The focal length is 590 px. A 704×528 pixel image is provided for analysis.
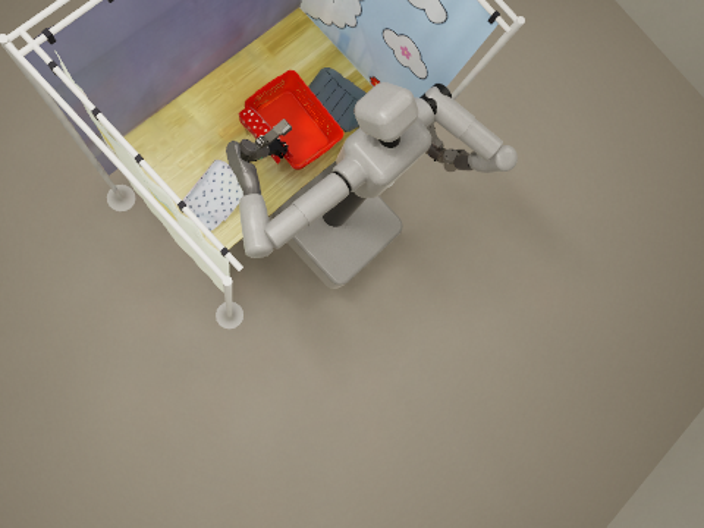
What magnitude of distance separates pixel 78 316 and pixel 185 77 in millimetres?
1335

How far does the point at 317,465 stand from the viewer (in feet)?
9.751

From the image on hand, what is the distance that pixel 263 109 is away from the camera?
7.880ft

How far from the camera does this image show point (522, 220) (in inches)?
133.30

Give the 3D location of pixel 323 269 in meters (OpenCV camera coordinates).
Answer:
(-0.139, 0.025, 2.854)

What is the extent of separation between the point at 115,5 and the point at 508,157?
127.6 centimetres

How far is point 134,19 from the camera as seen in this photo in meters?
1.695

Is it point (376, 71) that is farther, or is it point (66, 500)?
point (66, 500)

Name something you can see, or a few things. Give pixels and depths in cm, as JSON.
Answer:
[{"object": "red polka dot skirt", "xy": [258, 126], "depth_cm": 222.2}]

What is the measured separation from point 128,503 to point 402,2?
2.493 meters

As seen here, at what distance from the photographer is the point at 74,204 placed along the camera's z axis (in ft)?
9.548

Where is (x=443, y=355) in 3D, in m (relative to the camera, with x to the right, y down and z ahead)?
(0.491, 0.491, 3.183)

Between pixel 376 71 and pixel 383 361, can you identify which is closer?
pixel 376 71

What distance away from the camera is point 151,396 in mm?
2859

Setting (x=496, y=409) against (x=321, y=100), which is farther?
(x=496, y=409)

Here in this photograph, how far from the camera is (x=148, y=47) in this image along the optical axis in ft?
6.165

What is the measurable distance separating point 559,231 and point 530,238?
0.620 ft

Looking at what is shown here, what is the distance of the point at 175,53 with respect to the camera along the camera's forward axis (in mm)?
2041
